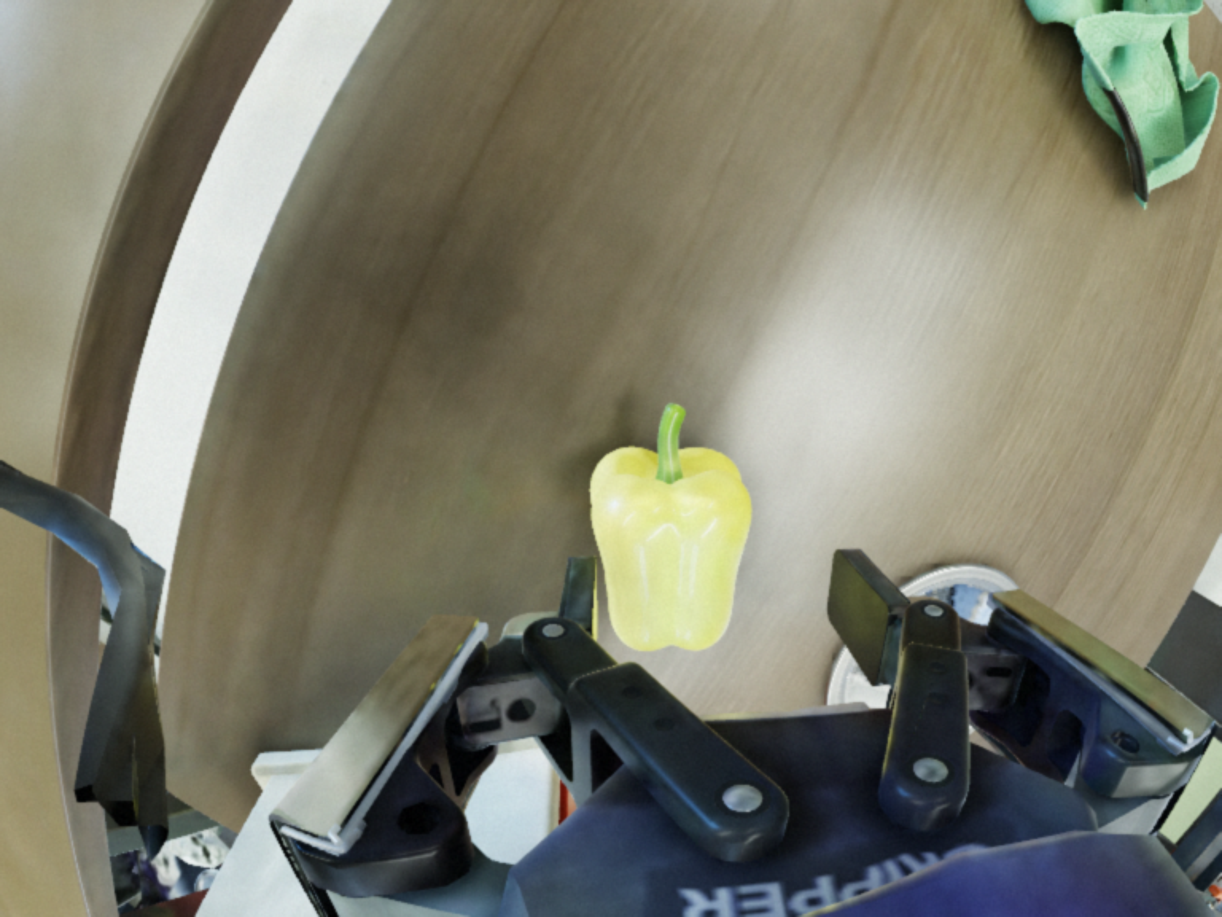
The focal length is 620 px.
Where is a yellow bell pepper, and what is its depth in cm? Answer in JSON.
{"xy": [691, 515], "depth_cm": 15.4}
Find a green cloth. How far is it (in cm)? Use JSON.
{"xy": [1125, 59], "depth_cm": 14.1}
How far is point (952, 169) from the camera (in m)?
0.17
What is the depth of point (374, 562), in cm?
20.3
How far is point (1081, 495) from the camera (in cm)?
20.4
